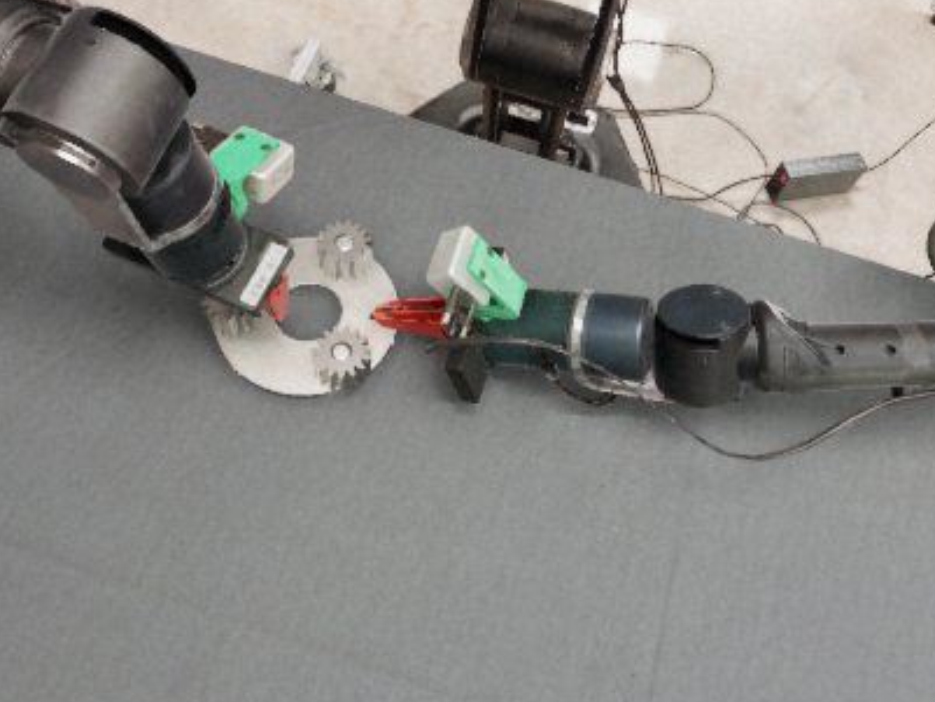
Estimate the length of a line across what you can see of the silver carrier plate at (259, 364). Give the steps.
True size ≈ 9.3 cm
Edge pixels: (228, 329), (332, 393)
Size in the image = √((332 − 228)² + (393 − 329)²) = 122 px
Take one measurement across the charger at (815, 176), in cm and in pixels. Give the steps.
True size ≈ 22.3 cm
Edge pixels: (767, 183), (864, 170)
Size in the image = √((864 − 767)² + (183 − 170)²) = 98 px
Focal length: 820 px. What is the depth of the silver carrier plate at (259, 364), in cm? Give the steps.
Depth = focal length × true size / size in the image = 820 × 9.3 / 122 = 62.5 cm
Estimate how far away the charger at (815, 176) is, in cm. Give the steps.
Depth = focal length × true size / size in the image = 820 × 22.3 / 98 = 186.6 cm
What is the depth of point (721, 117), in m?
2.057
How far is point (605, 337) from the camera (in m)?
0.543
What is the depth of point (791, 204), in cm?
194.5
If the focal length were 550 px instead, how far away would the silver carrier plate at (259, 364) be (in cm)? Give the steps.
Depth = focal length × true size / size in the image = 550 × 9.3 / 122 = 41.9 cm
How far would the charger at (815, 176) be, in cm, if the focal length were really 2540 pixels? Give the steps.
Depth = focal length × true size / size in the image = 2540 × 22.3 / 98 = 578.0 cm
